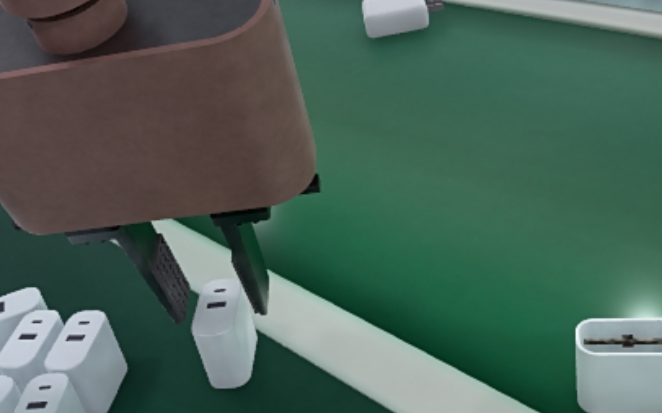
Input: Tell me the distance from the viewpoint to the white charger casing @ column 229, row 315. I need it in metres.
Output: 0.467
Input: camera to the point at column 282, row 46 distance pls
I need it in metres.
Output: 0.333
Input: Checking: how far is the point at column 80, row 325 from my camera right now in metres?
Output: 0.483
